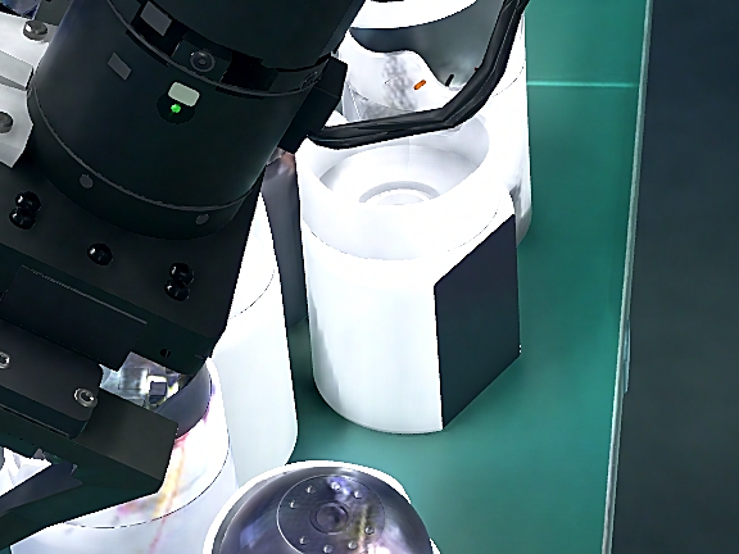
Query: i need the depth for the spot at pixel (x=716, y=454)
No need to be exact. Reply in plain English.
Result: 220 centimeters or so.
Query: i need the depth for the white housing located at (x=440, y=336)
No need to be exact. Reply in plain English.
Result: 110 centimeters or so.
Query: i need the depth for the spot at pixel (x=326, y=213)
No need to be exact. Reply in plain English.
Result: 108 centimeters or so.
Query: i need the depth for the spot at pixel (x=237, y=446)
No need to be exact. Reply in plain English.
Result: 109 centimeters or so.
